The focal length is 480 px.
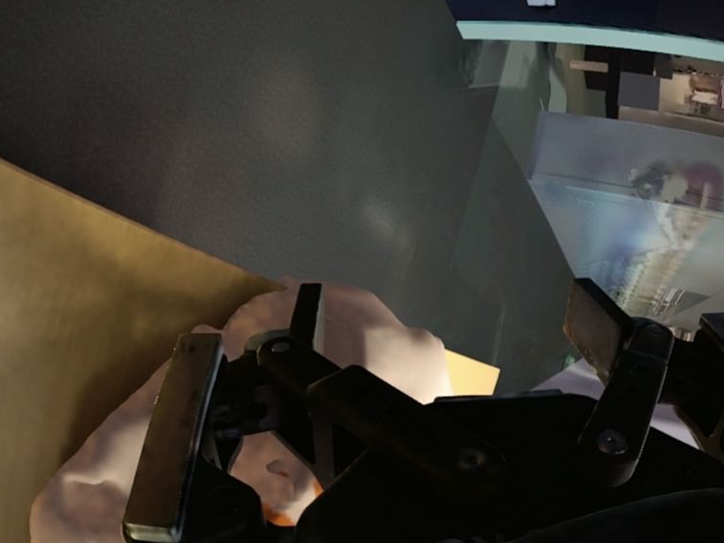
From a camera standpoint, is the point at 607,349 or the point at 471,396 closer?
the point at 471,396

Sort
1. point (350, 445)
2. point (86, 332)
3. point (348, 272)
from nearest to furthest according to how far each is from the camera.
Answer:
point (350, 445) < point (86, 332) < point (348, 272)

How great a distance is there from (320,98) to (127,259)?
1.26 meters

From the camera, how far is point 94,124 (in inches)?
29.96

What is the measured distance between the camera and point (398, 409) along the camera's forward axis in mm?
86

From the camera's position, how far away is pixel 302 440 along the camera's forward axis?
0.11 metres

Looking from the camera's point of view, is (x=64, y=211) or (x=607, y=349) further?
(x=607, y=349)

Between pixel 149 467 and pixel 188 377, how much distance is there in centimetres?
2.7

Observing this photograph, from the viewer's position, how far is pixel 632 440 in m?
0.07

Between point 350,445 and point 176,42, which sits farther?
point 176,42

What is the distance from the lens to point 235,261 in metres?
1.16

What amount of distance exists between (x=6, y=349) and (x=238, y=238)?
42.62 inches

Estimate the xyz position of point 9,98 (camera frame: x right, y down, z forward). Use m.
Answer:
(-0.588, -0.279, 0.605)

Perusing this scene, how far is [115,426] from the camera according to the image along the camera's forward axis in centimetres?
10.4

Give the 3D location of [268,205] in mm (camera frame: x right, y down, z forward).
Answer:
(-245, -171, 1219)

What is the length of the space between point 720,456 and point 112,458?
0.499ft

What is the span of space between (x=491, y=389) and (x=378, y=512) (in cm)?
53.3

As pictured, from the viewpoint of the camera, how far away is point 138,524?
2.31 inches

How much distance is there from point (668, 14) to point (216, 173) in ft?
5.51

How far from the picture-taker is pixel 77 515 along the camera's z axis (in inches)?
3.31

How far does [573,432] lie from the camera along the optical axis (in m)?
0.09

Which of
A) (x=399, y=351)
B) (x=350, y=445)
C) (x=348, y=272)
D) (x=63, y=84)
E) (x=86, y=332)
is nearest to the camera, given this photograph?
(x=350, y=445)

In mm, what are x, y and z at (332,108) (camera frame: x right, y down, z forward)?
(-88, -480, 1349)
